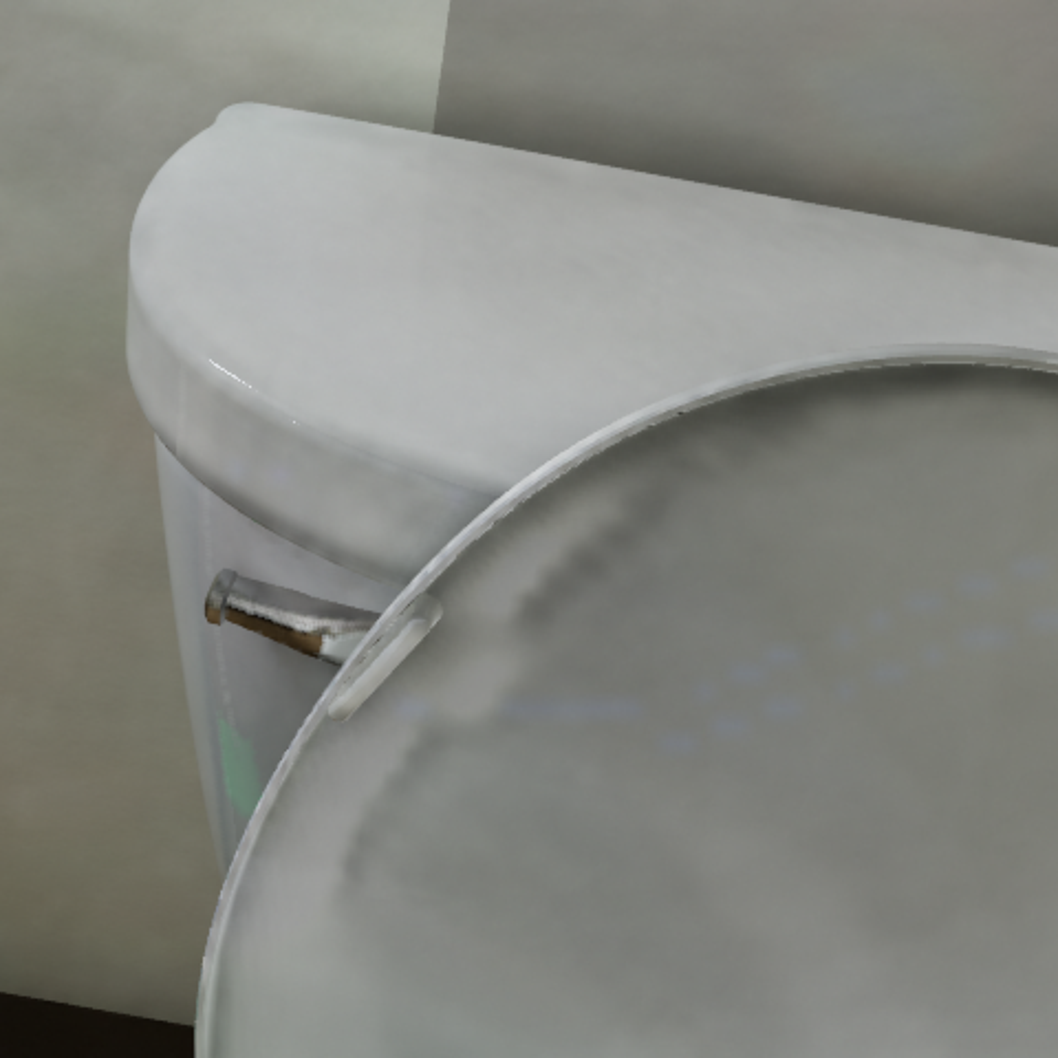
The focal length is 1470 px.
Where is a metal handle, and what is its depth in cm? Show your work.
Pixel: (294, 609)
Edges: (282, 644), (297, 591)
Size in pixels = sqrt((297 - 282)^2 + (644 - 591)^2) = 55 px
Physical size: about 1.6 cm
Depth = focal length * physical size / size in pixels = 1470 * 1.6 / 55 = 42.8 cm
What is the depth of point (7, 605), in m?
0.76
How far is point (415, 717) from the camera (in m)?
0.40
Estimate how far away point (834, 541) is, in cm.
35.8
